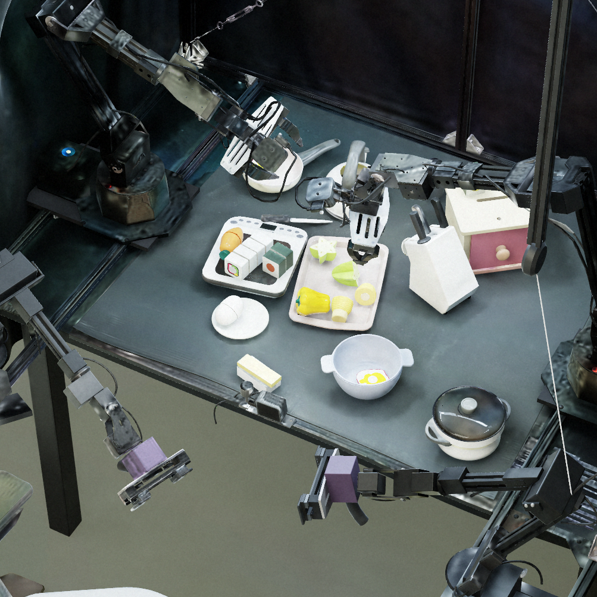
What distance is the blue gray pot at (351, 359) from the camera at? Answer in a sentence.
In this image, the depth of the blue gray pot at (351, 359) is roughly 3.56 m.
which is nearer, the dark lid at (468, 415) or the spot at pixel (519, 157)
Answer in a sentence.
The dark lid at (468, 415) and the spot at pixel (519, 157) differ in depth, and the closer of them is the dark lid at (468, 415).
I need to know if the white toy pot at (452, 444) is closer than 7 m to the camera. Answer yes or no.
yes
distance camera the sushi slice at (275, 262)
Answer in a sentence.
The depth of the sushi slice at (275, 262) is 3.64 m.
